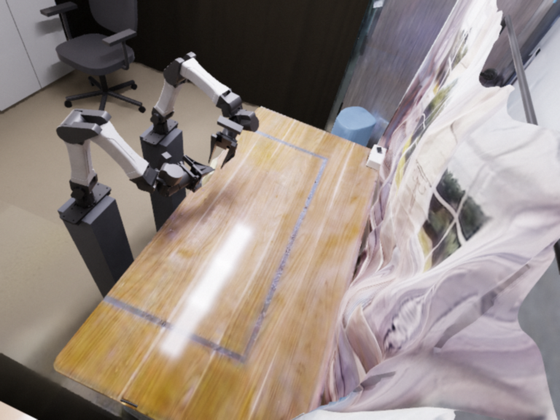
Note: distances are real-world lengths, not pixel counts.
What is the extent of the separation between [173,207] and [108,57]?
1533mm

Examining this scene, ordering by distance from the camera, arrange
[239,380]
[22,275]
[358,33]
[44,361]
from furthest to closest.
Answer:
1. [358,33]
2. [22,275]
3. [44,361]
4. [239,380]

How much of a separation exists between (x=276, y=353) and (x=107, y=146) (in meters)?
0.818

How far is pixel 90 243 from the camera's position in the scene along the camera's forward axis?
1348 millimetres

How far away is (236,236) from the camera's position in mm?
1304

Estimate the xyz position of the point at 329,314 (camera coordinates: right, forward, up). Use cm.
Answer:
(17.4, 116.9, -36.4)

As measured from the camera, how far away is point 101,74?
2.523m

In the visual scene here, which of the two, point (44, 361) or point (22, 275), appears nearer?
point (44, 361)

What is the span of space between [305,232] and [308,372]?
0.531m

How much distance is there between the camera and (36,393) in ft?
5.217

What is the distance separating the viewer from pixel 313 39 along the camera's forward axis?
2.705 meters

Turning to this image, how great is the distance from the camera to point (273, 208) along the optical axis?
4.683 feet

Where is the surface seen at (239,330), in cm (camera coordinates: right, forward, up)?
(-13.0, 107.9, -38.7)

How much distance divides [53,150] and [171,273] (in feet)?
6.680

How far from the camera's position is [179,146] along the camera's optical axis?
1671 millimetres

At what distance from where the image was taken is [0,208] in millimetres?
2162

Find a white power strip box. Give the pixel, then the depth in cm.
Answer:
[375,152], 171.6 cm

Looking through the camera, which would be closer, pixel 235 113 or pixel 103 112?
pixel 103 112
